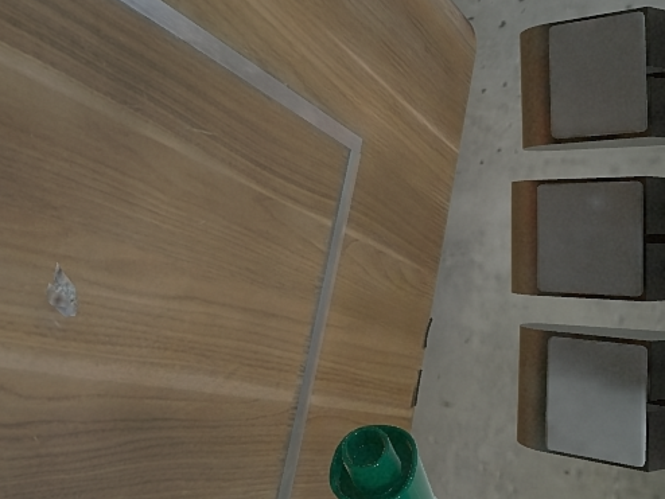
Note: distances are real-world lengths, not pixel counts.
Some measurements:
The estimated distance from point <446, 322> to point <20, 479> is 20.9 inches.
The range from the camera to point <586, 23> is 5.6 inches.
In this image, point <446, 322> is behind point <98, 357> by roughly 14.5 inches.
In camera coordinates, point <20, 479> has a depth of 16.0 inches.
